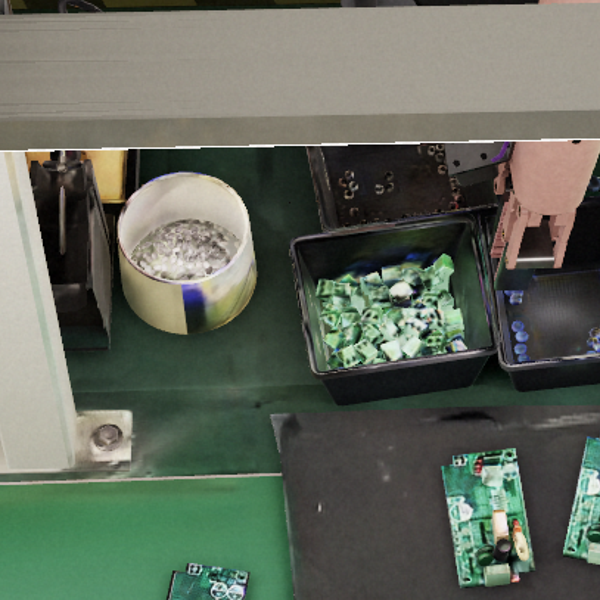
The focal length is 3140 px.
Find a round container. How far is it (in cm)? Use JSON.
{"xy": [161, 193], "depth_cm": 195.6}
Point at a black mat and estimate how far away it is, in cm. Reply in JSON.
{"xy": [373, 509], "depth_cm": 188.0}
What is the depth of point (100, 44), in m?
1.208
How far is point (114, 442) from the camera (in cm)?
190.4
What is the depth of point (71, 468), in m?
1.897
